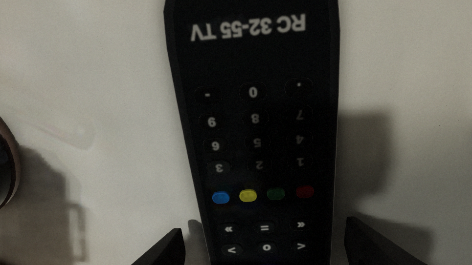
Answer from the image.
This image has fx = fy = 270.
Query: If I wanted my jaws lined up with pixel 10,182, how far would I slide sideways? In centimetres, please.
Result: 9.9 centimetres left
